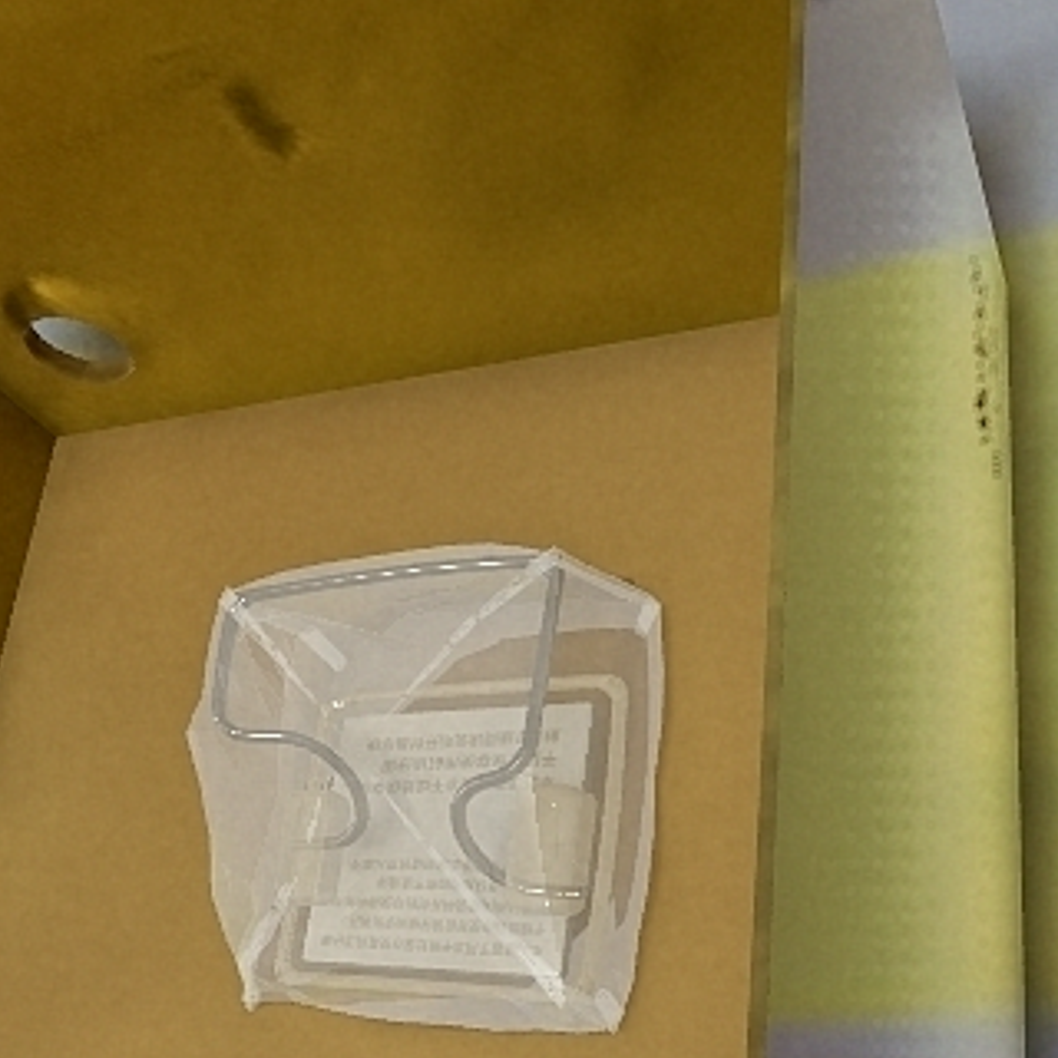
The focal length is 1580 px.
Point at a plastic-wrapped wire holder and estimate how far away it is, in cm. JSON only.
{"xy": [474, 788], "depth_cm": 24.3}
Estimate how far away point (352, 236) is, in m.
0.284
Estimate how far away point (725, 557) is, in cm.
27.8
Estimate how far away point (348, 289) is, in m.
0.298
